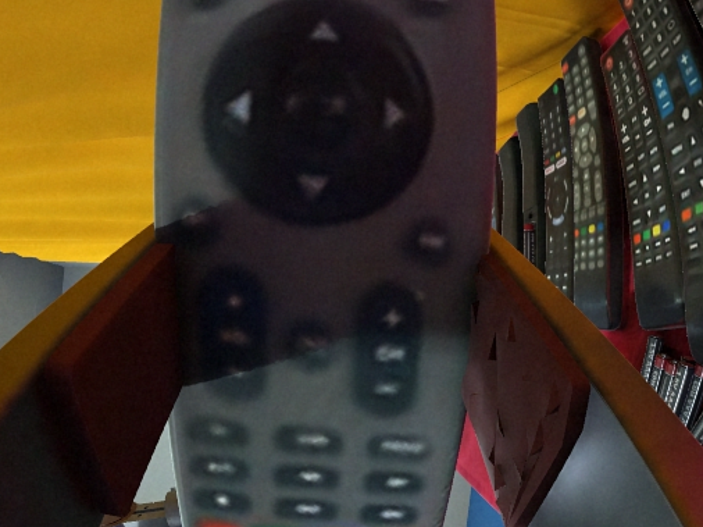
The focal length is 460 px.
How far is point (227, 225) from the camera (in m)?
0.06
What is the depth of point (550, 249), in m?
0.33
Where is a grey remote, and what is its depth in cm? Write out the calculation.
Pixel: (313, 219)
Endpoints: (176, 276), (472, 276)
Size in the image = 472 - 176 = 296 px
Physical size ≈ 4.1 cm
Depth = focal length × physical size / size in the image = 460 × 4.1 / 296 = 6.4 cm
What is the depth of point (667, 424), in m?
0.03
